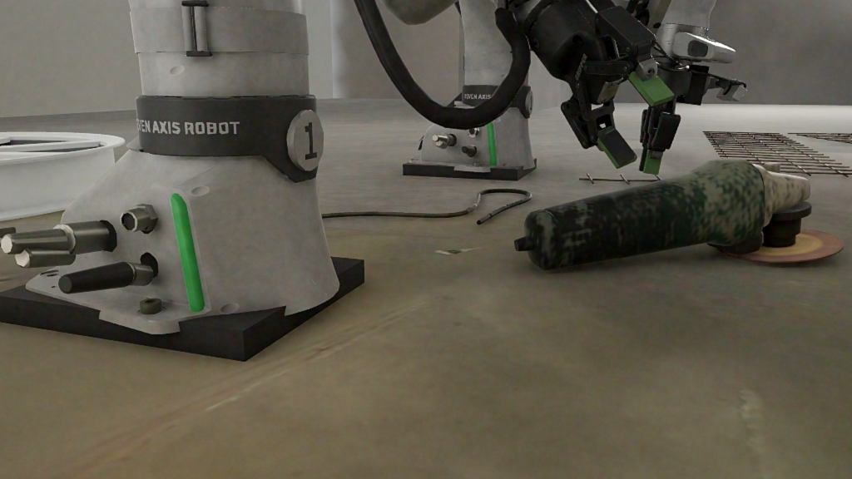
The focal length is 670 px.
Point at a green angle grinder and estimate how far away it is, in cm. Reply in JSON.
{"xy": [725, 195], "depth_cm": 58.4}
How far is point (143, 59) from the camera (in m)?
0.420
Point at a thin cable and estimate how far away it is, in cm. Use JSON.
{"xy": [415, 214], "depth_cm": 80.9}
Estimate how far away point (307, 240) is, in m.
0.457
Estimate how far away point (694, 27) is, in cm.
99.8
